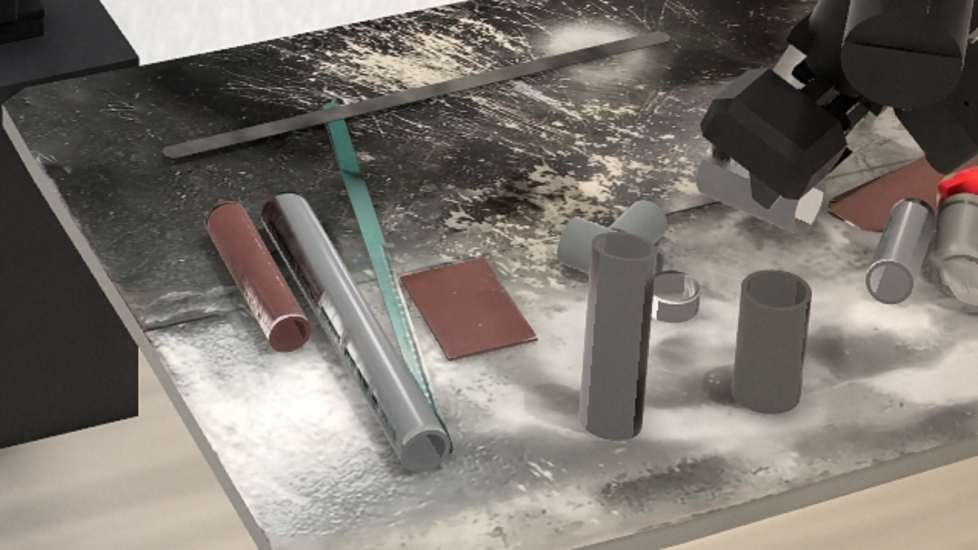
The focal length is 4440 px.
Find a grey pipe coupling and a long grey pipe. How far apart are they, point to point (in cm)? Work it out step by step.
Grey pipe coupling: pixel (771, 338), depth ≈ 212.4 cm
Long grey pipe: pixel (316, 283), depth ≈ 218.8 cm
Gap in the image plane ≈ 22.0 cm
Depth gap = 218.8 − 212.4 = 6.4 cm
Distance = √(gap in the image plane² + depth gap²) = √(22.0² + 6.4²) = 22.9 cm
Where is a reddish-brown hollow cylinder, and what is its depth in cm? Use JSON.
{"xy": [254, 288], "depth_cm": 218.8}
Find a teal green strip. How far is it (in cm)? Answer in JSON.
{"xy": [345, 148], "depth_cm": 231.8}
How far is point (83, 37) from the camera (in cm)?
240.2
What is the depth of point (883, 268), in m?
2.24
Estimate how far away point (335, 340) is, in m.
2.16
